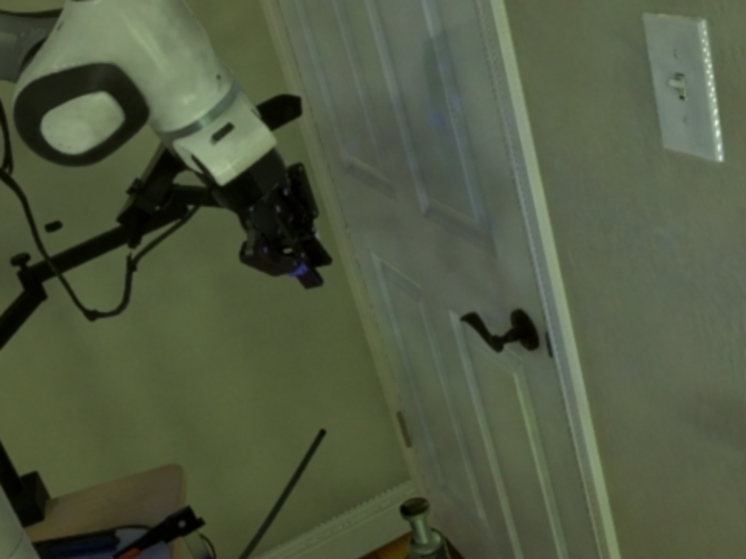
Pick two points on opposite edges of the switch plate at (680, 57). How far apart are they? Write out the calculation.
Physical size ≈ 12.4 cm
Edge pixels: (673, 15), (692, 154)
Apparent size = √((692 - 673)² + (154 - 15)²) = 140 px
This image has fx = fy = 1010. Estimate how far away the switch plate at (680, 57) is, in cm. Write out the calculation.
Distance from the camera = focal length · physical size / apparent size = 1010 · 12.4 / 140 = 89.5 cm
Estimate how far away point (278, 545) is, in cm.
236.2
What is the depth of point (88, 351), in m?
2.031
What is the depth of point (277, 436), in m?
2.273
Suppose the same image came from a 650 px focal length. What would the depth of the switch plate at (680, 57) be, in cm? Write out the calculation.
Distance from the camera = focal length · physical size / apparent size = 650 · 12.4 / 140 = 57.6 cm
